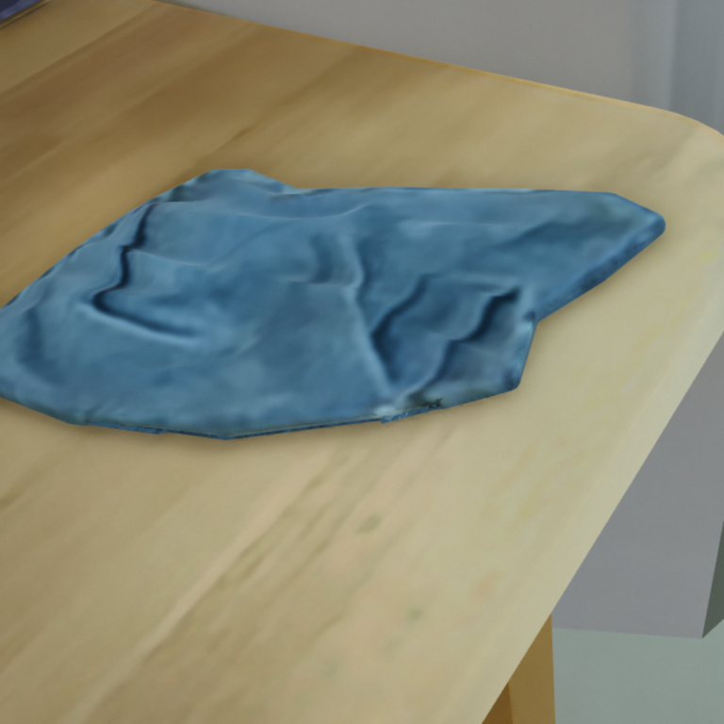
Which one is less deep in the scene, the blue cloth at (205, 343) or the point at (305, 211)? The blue cloth at (205, 343) and the point at (305, 211) differ in depth, and the closer of them is the blue cloth at (205, 343).
From this vantage point, how far off is the point at (47, 414)? The camera is separated from the point at (47, 414) by 28.1 centimeters.
Estimate the distance from the camera to the point at (353, 422). The distance between the camera and the point at (353, 422) comes out to 25.8 centimeters.
At what distance from the camera does the point at (360, 310) appear? The picture puts the point at (360, 310) at a depth of 27.2 centimeters.
